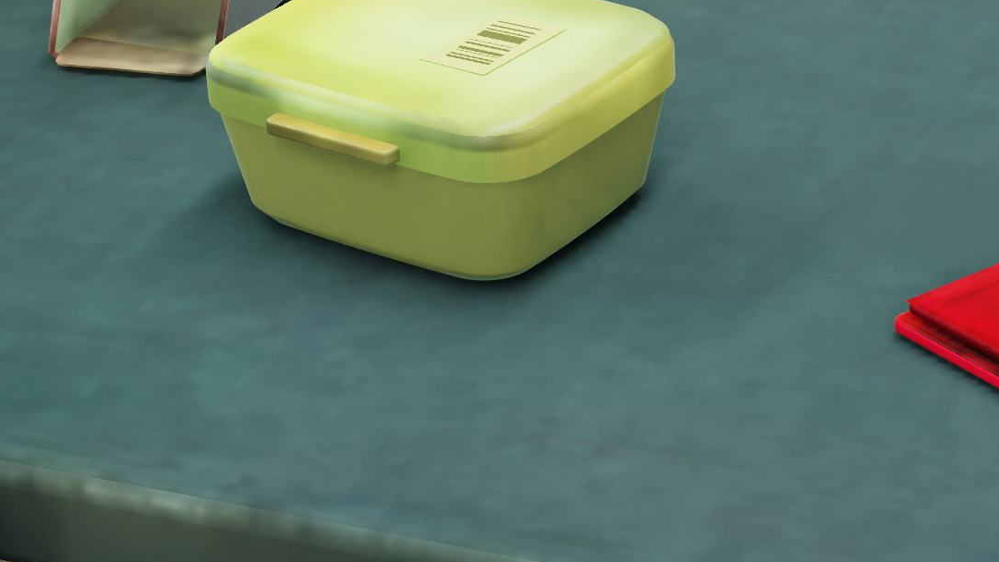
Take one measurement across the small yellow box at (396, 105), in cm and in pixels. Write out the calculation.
Physical size ≈ 10.5 cm
Opposite edges: (208, 58), (647, 168)
Size in the image = √((647 − 208)² + (168 − 58)²) = 453 px
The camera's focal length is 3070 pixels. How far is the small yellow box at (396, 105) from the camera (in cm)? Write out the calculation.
Distance = focal length × physical size / size in the image = 3070 × 10.5 / 453 = 71.2 cm
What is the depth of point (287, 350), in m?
0.674
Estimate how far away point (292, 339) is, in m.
0.678
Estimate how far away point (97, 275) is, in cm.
71.1
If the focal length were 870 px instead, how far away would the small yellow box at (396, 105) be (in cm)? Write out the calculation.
Distance = focal length × physical size / size in the image = 870 × 10.5 / 453 = 20.2 cm
